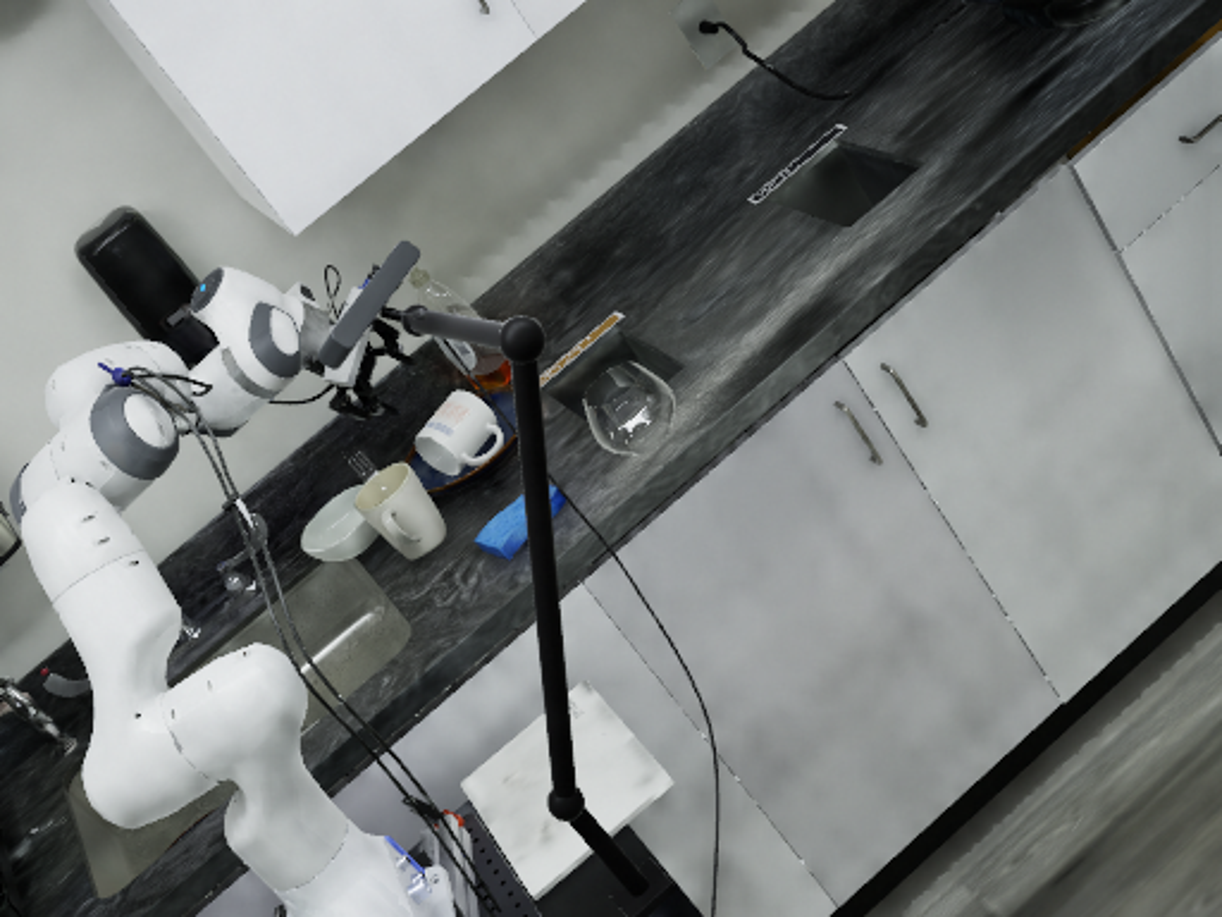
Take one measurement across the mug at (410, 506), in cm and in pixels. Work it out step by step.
Physical size: about 8.2 cm
Edges: (381, 532), (427, 492)
Apparent size = sqrt((427 - 381)^2 + (532 - 492)^2) = 61 px
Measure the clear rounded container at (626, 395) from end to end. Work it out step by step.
Physical size: about 11.3 cm
Edges: (598, 441), (659, 379)
Apparent size = sqrt((659 - 598)^2 + (441 - 379)^2) = 87 px
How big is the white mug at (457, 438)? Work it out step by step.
Physical size: about 12.1 cm
Edges: (431, 465), (488, 408)
Apparent size = sqrt((488 - 431)^2 + (465 - 408)^2) = 81 px
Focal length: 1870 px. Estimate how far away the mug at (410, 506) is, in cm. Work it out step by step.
Depth = focal length * physical size / apparent size = 1870 * 8.2 / 61 = 251.4 cm
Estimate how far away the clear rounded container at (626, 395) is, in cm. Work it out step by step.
Depth = focal length * physical size / apparent size = 1870 * 11.3 / 87 = 242.9 cm
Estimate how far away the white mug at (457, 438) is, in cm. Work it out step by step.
Depth = focal length * physical size / apparent size = 1870 * 12.1 / 81 = 279.3 cm
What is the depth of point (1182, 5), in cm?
255.2
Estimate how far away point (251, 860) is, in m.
1.981
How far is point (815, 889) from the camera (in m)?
2.702
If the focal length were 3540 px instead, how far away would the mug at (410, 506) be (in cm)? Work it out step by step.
Depth = focal length * physical size / apparent size = 3540 * 8.2 / 61 = 475.9 cm
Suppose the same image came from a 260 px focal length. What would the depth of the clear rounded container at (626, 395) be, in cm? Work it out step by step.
Depth = focal length * physical size / apparent size = 260 * 11.3 / 87 = 33.8 cm
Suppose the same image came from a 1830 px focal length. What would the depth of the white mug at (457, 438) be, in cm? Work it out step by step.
Depth = focal length * physical size / apparent size = 1830 * 12.1 / 81 = 273.4 cm
